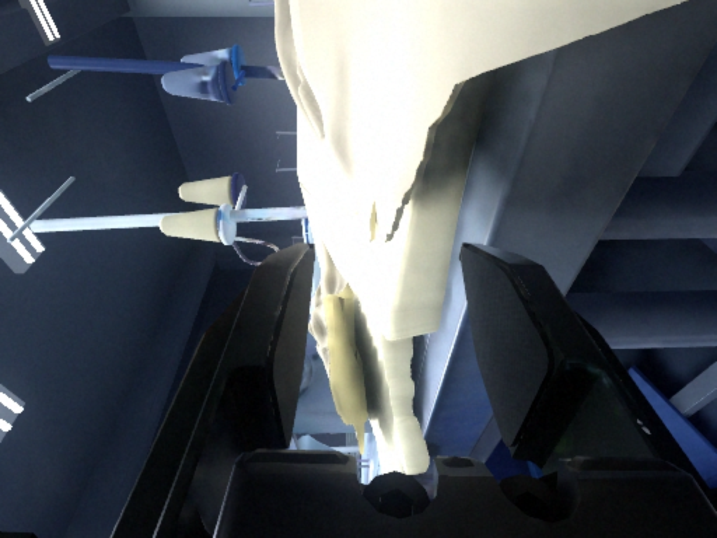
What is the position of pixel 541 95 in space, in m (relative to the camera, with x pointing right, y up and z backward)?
(0.047, 0.045, -0.096)

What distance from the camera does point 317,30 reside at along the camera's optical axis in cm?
18.0

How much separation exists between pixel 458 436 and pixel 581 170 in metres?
0.199

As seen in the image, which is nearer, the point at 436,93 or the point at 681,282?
the point at 436,93

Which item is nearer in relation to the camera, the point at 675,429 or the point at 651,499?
the point at 651,499

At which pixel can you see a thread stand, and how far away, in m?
(189, 224), 0.684 m

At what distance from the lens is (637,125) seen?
0.103 meters

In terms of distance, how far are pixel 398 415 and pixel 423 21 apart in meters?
0.231

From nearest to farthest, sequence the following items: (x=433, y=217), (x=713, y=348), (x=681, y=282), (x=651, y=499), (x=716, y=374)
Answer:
1. (x=651, y=499)
2. (x=433, y=217)
3. (x=716, y=374)
4. (x=713, y=348)
5. (x=681, y=282)

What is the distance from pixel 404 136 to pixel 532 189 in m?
0.045

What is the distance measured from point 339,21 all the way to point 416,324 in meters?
0.149

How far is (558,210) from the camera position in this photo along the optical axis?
0.400 ft

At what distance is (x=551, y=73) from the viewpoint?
0.303 feet

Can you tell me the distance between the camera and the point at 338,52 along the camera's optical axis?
173mm

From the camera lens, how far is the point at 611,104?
98 millimetres

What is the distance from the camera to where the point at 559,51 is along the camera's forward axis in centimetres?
8.9

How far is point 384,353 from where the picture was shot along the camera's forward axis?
9.38 inches

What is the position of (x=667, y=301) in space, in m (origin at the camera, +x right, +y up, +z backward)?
(0.506, -0.054, -0.610)
